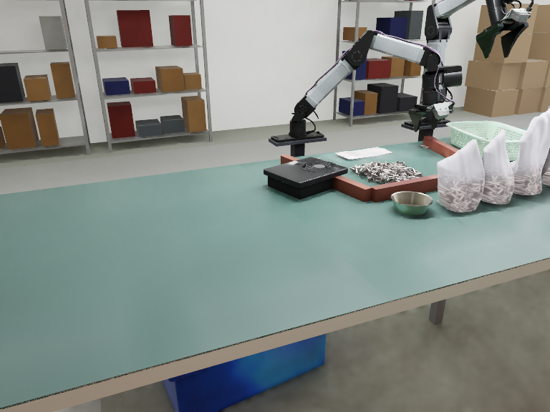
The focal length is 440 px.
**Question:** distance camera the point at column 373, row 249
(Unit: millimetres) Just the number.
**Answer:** 902

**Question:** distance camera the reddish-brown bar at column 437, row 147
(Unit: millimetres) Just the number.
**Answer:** 1539

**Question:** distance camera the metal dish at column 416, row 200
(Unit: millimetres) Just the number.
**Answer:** 1114

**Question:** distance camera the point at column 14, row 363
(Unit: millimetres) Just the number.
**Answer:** 611

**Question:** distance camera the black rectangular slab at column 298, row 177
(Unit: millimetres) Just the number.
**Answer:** 1164

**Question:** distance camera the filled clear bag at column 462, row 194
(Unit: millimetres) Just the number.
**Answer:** 1047

